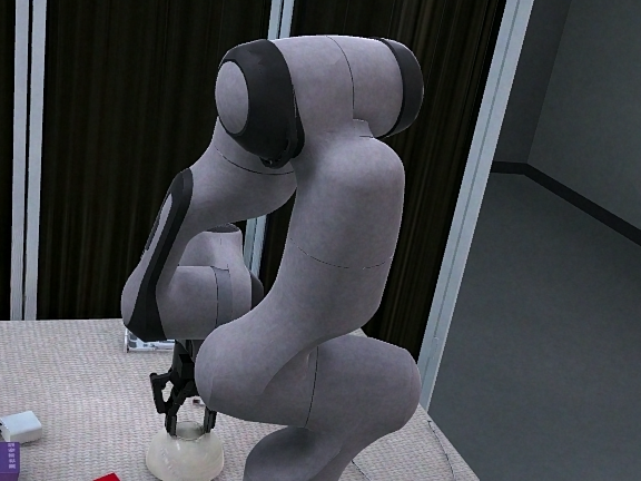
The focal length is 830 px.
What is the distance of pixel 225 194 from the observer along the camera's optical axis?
0.938 meters

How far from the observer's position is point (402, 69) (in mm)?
821

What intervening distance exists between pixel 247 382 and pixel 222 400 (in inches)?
1.51

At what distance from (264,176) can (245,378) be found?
22.0cm

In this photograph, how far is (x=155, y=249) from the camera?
1002mm

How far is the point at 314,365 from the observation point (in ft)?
2.932

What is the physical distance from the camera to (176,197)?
96.2 centimetres

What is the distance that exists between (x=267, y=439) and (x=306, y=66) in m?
0.460

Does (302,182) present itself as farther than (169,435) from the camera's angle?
No

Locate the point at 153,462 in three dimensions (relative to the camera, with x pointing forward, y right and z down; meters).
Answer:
(1.272, -0.255, 0.339)

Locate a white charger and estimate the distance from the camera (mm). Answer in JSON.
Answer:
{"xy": [23, 425], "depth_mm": 1292}

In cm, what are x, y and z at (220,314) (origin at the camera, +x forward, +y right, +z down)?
(107.1, -12.8, 9.5)

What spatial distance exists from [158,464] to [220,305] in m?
0.343

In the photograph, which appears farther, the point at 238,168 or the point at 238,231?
the point at 238,231

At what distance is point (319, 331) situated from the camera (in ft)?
2.746

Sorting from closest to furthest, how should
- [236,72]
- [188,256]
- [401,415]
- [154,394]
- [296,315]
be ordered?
1. [236,72]
2. [296,315]
3. [401,415]
4. [188,256]
5. [154,394]

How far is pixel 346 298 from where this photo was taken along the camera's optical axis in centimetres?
81.6

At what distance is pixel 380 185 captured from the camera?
0.763 metres
